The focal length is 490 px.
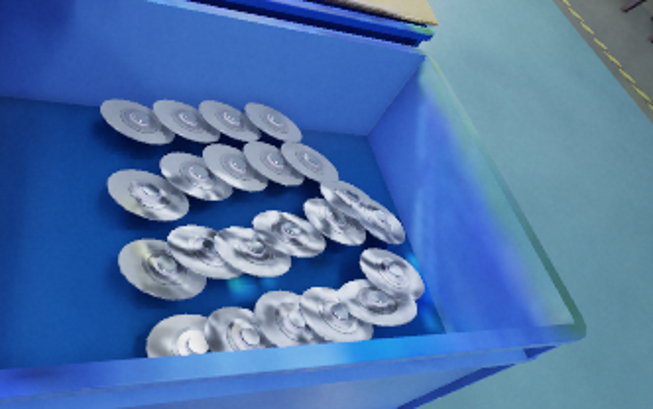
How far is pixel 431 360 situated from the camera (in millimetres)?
503

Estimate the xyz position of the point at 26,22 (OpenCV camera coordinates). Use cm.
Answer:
(-34.5, -20.7, 51.5)

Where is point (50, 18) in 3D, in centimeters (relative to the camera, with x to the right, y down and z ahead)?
(-31.9, -21.2, 52.0)

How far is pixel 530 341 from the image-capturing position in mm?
494

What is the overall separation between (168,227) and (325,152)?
30.6cm

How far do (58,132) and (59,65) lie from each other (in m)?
0.08

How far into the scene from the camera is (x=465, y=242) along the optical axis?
669 mm

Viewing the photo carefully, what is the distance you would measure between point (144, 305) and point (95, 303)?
0.05m

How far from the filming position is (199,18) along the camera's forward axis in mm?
581

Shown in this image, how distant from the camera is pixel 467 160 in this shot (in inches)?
26.49

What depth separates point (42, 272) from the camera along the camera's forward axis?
0.48 metres

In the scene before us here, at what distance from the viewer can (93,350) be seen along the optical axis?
45.9 cm

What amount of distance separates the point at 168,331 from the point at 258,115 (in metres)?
0.35

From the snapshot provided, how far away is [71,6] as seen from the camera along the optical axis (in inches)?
20.37

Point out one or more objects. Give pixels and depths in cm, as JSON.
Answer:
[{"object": "blue crate", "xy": [40, 406], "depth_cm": 32.0}]
